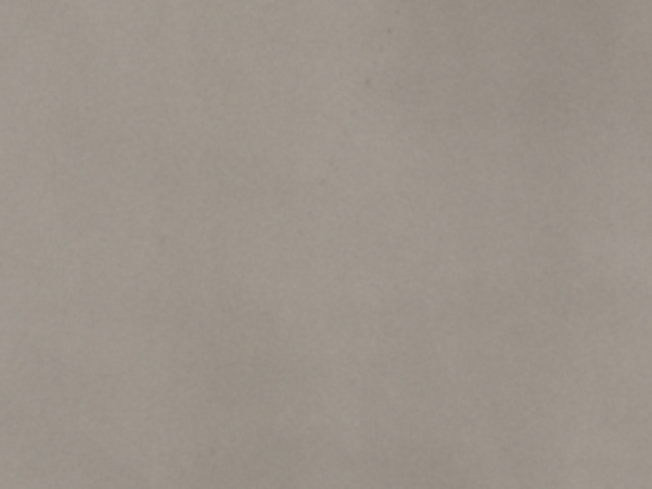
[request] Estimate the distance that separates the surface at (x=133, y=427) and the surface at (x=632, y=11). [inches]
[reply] Best guess: 1.3 in.
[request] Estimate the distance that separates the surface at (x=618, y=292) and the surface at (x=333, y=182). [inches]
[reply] Best guess: 0.6 in.
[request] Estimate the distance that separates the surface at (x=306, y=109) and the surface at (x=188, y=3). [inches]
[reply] Best guess: 0.3 in.
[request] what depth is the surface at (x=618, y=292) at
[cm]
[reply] Roughly 9.2 cm.
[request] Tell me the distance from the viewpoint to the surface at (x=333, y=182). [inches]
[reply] Estimated at 3.6 in.
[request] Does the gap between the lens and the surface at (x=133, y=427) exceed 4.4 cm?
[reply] yes
